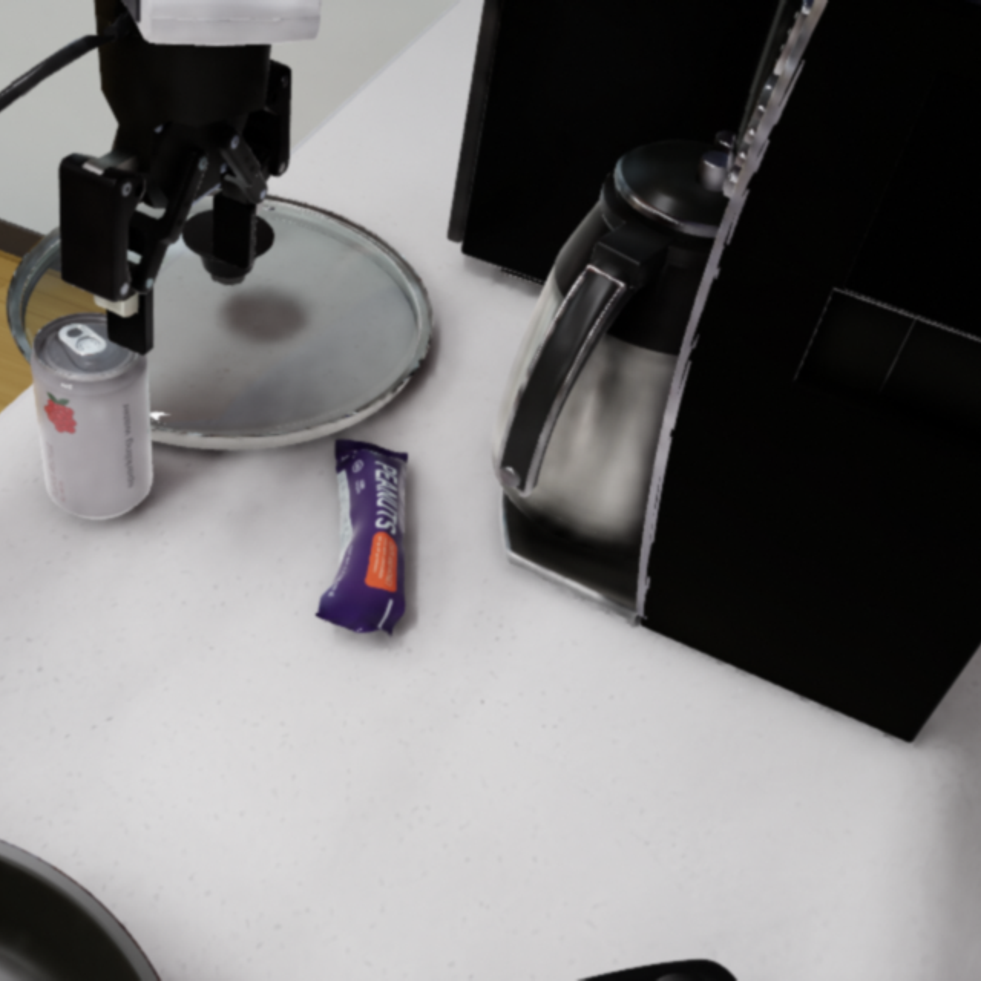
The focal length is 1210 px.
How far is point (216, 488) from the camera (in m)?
0.701
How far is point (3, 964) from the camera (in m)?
0.484
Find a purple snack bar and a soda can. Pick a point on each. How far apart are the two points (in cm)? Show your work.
Purple snack bar: at (371, 512), depth ~ 66.9 cm
Soda can: at (80, 390), depth ~ 60.0 cm
Difference in the image plane ~ 15.2 cm
Depth difference = 66.9 - 60.0 = 6.9 cm
Total distance = sqrt(difference in the image plane**2 + depth difference**2) = sqrt(15.2**2 + 6.9**2) = 16.7 cm
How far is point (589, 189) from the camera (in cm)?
81.0
